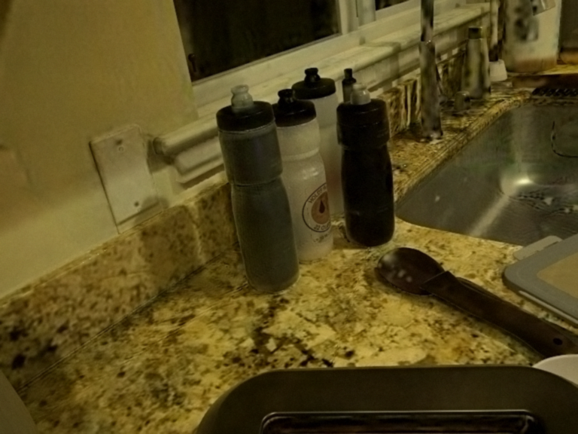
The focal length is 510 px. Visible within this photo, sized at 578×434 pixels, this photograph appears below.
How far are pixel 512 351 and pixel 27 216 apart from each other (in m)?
0.534

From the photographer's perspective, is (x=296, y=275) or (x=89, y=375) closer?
(x=89, y=375)

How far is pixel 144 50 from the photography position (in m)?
0.644

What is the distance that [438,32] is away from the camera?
4.051ft

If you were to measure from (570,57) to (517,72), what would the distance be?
6.11 inches

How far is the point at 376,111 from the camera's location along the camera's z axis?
65.2 cm

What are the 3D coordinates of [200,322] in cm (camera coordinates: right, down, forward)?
(-11.0, 13.0, 63.5)

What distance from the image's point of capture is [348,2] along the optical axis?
1085 mm

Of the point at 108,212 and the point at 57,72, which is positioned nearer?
the point at 57,72

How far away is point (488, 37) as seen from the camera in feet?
5.092

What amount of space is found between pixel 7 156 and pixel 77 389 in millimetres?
261

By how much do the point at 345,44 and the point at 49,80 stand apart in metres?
0.683

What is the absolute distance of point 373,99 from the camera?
67.9 centimetres

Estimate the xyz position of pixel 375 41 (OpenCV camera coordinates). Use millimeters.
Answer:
(192, -391, 1142)

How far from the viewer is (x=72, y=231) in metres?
0.610

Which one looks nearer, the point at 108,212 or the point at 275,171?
the point at 275,171

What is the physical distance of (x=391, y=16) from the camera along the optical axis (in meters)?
1.263

